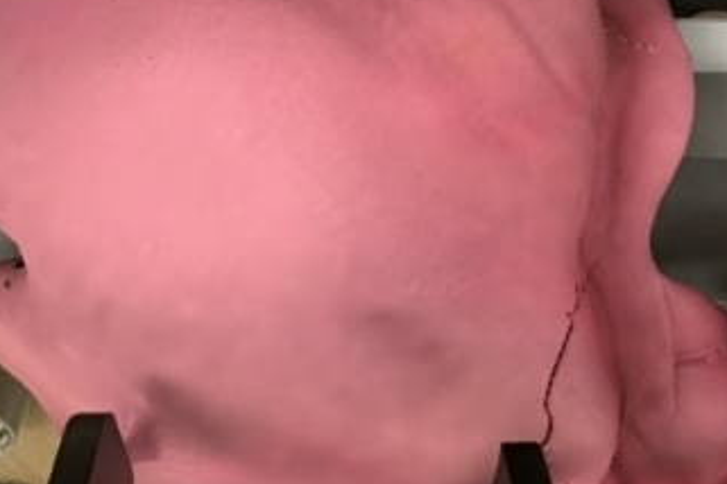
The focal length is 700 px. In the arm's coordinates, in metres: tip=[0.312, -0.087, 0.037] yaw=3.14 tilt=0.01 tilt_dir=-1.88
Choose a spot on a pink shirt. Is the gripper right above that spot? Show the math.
Pink shirt: pixel (415, 265)
Where the gripper would land: (304, 344)
Offset right in the image ≈ 0.017 m
Offset up in the image ≈ 0.031 m
Image right, in the arm's axes = (cos(yaw), sin(yaw)) = (cos(3.14), sin(3.14)) = (-1.000, 0.002)
Image up, in the arm's axes = (-sin(yaw), cos(yaw)) = (-0.002, -1.000)
Move = offset right * image right + offset up * image up = 0.017 * (-1.000, 0.002) + 0.031 * (-0.002, -1.000) = (-0.017, -0.031) m
Goal = tip + move = (0.312, -0.087) + (-0.017, -0.031) = (0.295, -0.118) m
Distance to move = sqrt((-0.017)^2 + (-0.031)^2) = 0.035 m
Lined up (within 0.02 m)? 0.035 >= 0.02, so no
